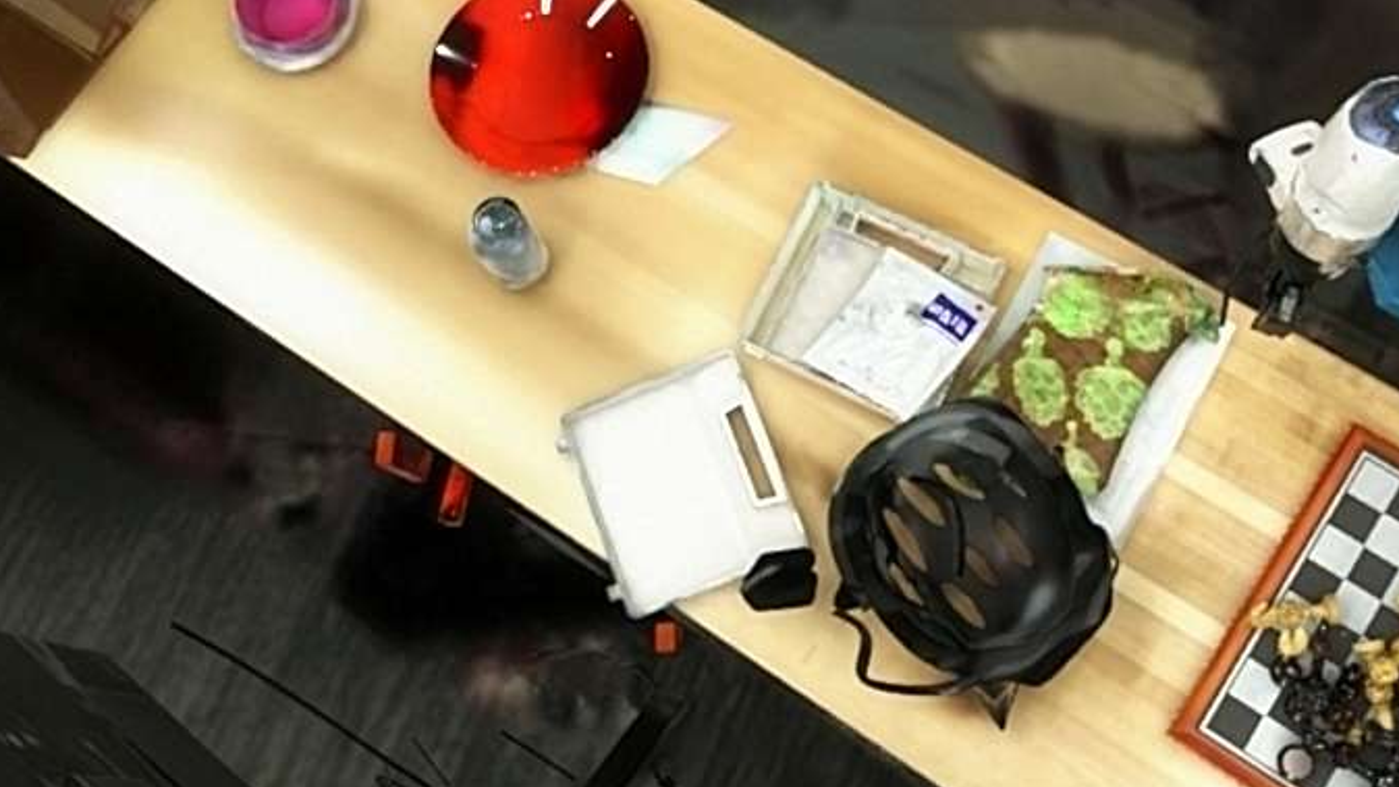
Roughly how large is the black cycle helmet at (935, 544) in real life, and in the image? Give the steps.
Physical size: about 27.7 cm
Opposite edges: (850, 463), (1062, 666)
Size in the image = sqrt((1062 - 850)^2 + (666 - 463)^2) = 294 px
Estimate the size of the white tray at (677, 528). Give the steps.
Physical size: about 23.1 cm
Opposite edges: (636, 386), (715, 587)
Size in the image = sqrt((715 - 636)^2 + (587 - 386)^2) = 216 px
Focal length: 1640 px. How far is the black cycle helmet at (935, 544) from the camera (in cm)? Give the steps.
Distance = focal length * physical size / size in the image = 1640 * 27.7 / 294 = 154.5 cm
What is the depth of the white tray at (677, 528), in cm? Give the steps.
Distance = focal length * physical size / size in the image = 1640 * 23.1 / 216 = 175.4 cm
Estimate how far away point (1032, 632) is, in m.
1.55
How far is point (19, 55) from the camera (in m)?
1.85
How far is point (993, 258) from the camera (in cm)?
179.3
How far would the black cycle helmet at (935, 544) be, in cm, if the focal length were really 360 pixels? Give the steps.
Distance = focal length * physical size / size in the image = 360 * 27.7 / 294 = 33.9 cm
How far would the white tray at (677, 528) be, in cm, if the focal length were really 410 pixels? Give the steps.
Distance = focal length * physical size / size in the image = 410 * 23.1 / 216 = 43.8 cm
